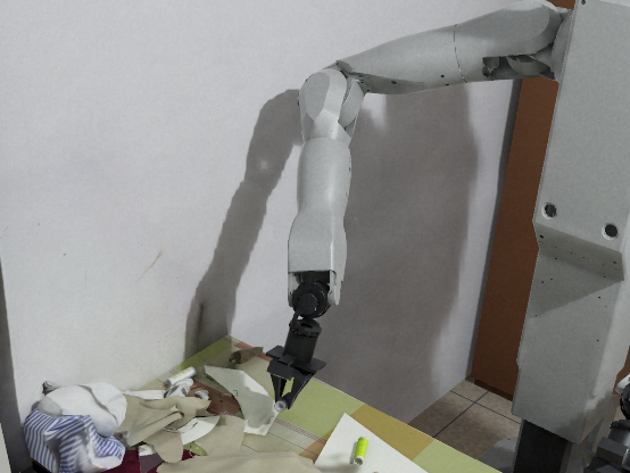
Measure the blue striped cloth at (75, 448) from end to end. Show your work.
True size ~ 17.0 cm
Edge pixels: (30, 413), (104, 470)
Size in the image = sqrt((104 - 30)**2 + (470 - 413)**2) = 93 px
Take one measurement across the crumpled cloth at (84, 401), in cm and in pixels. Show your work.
True size ~ 15.8 cm
Edge pixels: (42, 384), (124, 418)
Size in the image = sqrt((124 - 42)**2 + (418 - 384)**2) = 89 px
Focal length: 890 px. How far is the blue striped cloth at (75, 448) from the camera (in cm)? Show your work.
Distance from the camera = focal length * true size / size in the image = 890 * 17.0 / 93 = 162.7 cm
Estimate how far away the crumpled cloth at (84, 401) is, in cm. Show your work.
Distance from the camera = focal length * true size / size in the image = 890 * 15.8 / 89 = 158.0 cm
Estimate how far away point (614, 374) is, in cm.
184.9
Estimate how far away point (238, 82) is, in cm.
180.5
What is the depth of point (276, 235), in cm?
209.8
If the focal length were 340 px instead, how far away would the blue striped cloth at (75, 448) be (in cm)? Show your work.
Distance from the camera = focal length * true size / size in the image = 340 * 17.0 / 93 = 62.2 cm
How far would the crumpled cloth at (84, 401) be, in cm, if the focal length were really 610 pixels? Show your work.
Distance from the camera = focal length * true size / size in the image = 610 * 15.8 / 89 = 108.3 cm
